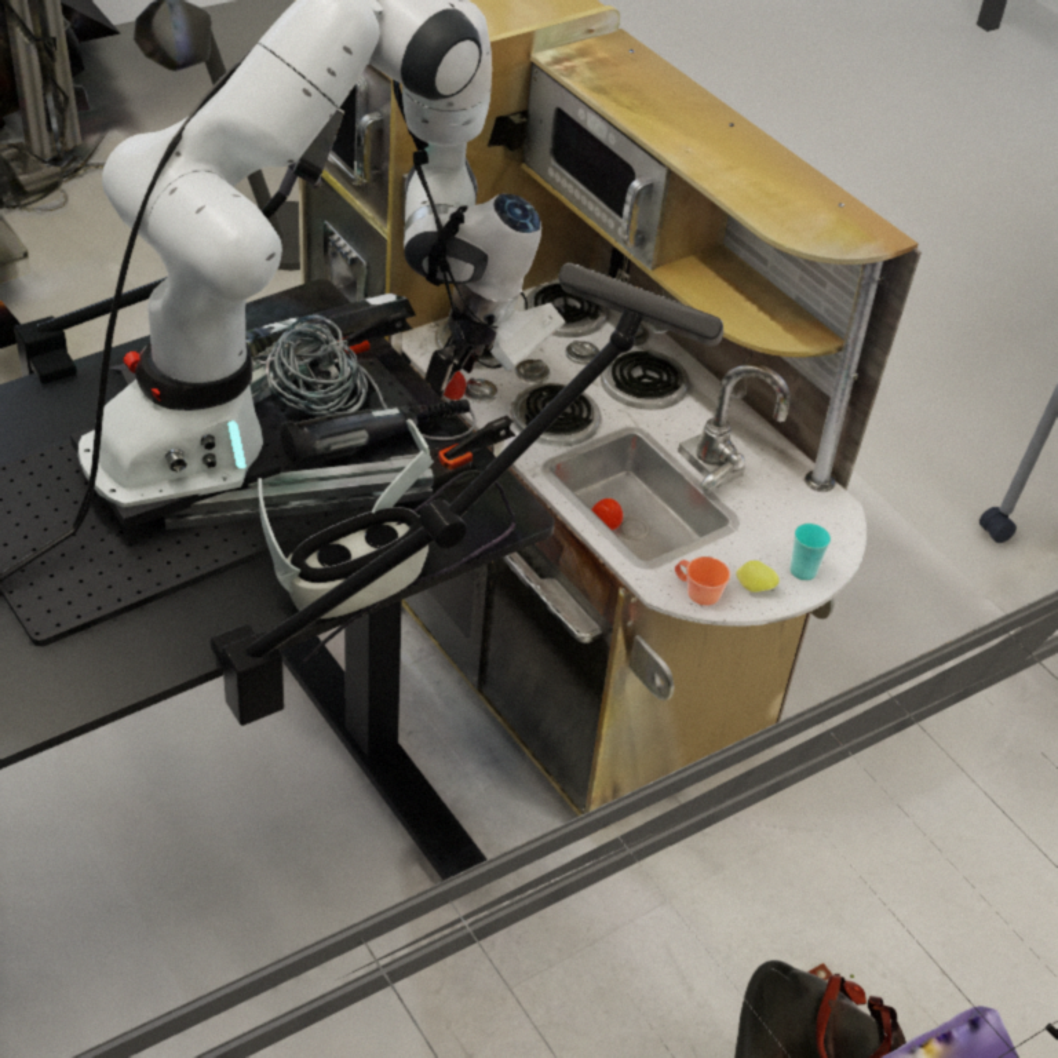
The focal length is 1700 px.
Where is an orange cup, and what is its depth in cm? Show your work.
Position in the image: (703, 573)
Edge pixels: (690, 597), (710, 556)
Span in pixels = sqrt((710 - 690)^2 + (597 - 556)^2) = 46 px
True span: about 6.1 cm
Distance = focal length * true span / span in pixels = 1700 * 6.1 / 46 = 225.4 cm
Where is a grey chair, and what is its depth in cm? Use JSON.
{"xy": [995, 517], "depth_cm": 321.5}
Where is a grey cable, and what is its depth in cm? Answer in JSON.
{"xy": [305, 335], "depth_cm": 227.7}
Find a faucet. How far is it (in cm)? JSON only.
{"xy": [750, 369], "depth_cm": 232.4}
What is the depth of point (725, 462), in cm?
241.5
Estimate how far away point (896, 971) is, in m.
2.54
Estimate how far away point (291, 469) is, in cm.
216.5
